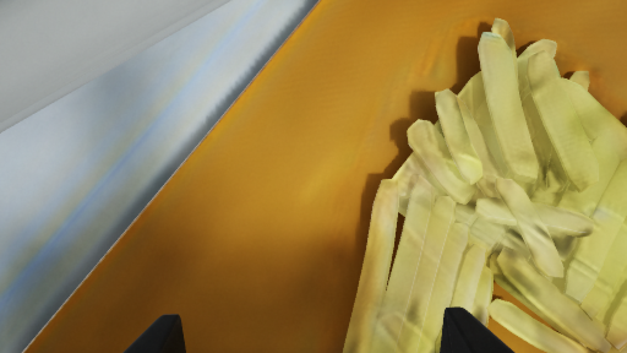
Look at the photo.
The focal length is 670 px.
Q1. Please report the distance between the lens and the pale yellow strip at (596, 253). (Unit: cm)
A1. 14.0

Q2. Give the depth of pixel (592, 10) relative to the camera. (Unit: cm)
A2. 16.7

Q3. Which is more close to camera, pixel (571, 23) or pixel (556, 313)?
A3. pixel (556, 313)

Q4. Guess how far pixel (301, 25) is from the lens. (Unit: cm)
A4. 18.2

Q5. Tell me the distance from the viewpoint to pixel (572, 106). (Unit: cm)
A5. 15.0

